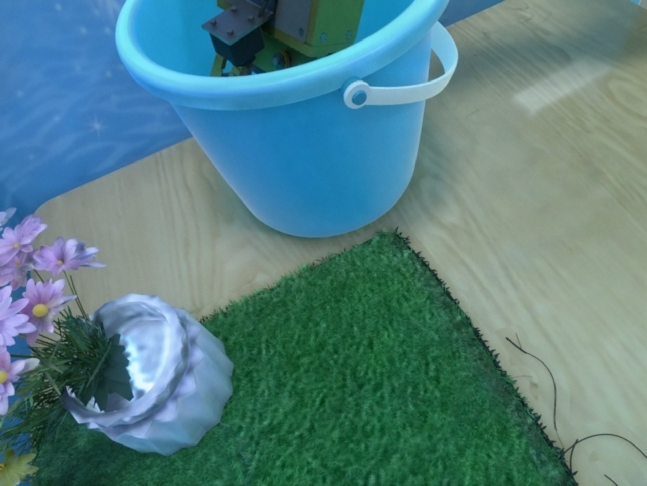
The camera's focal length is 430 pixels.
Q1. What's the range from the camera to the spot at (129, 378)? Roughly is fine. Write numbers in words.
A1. Twenty-six centimetres

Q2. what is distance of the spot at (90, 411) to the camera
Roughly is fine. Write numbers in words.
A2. Twenty-five centimetres

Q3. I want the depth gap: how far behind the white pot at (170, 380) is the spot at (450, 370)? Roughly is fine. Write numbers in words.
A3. Four centimetres

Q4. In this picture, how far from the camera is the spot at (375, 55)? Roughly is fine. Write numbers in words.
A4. Twenty-two centimetres

